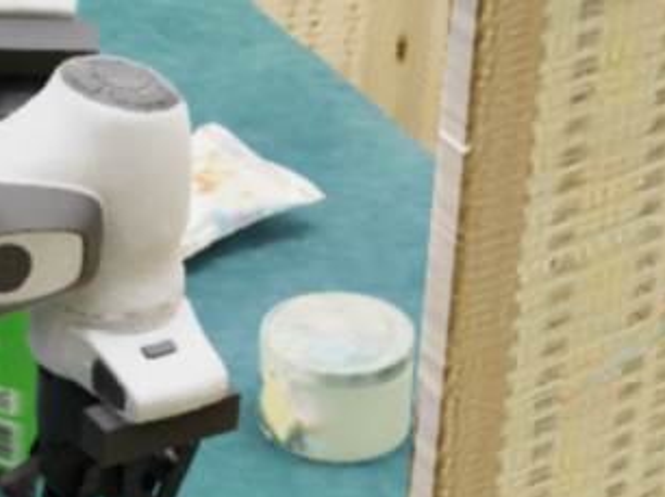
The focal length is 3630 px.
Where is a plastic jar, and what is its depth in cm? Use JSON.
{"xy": [361, 417], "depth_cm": 232.2}
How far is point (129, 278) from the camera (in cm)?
203.3
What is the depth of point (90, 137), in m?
1.981
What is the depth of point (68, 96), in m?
1.987
